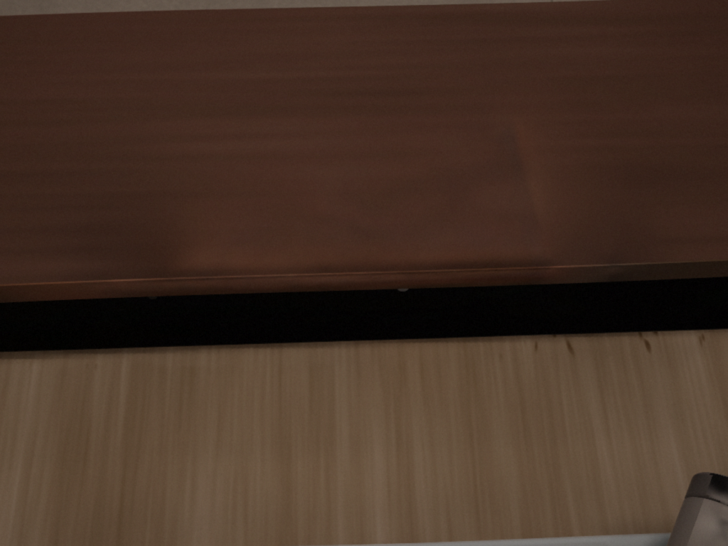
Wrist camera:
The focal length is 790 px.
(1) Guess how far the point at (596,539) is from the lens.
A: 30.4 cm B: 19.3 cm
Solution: A
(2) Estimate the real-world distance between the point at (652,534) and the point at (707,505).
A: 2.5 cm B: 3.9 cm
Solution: B
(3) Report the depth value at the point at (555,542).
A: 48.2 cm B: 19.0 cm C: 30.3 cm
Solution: C
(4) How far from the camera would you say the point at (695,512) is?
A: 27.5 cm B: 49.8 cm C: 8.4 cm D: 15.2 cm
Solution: A
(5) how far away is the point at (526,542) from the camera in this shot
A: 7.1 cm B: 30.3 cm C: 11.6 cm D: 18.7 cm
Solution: B
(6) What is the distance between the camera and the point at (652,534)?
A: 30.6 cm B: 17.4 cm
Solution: A
